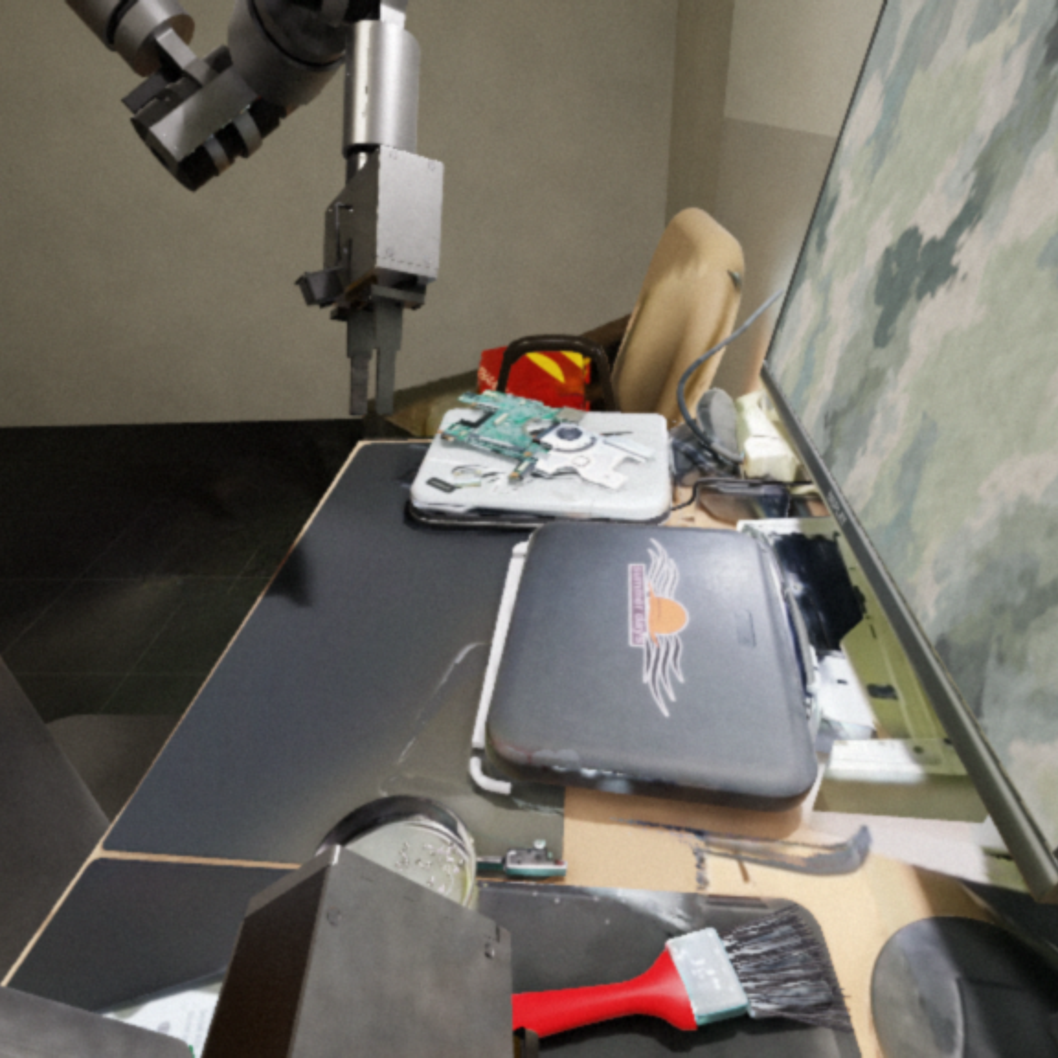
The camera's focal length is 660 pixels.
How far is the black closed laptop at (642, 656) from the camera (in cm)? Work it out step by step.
True size ≈ 21.1 cm
Edge pixels: (505, 639), (821, 680)
Size in pixels = √((821 - 505)² + (680 - 639)²) = 319 px
Depth = focal length × true size / size in pixels = 660 × 21.1 / 319 = 43.7 cm
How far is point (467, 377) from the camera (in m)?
2.312
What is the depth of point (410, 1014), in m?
0.175
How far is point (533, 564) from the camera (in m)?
0.544
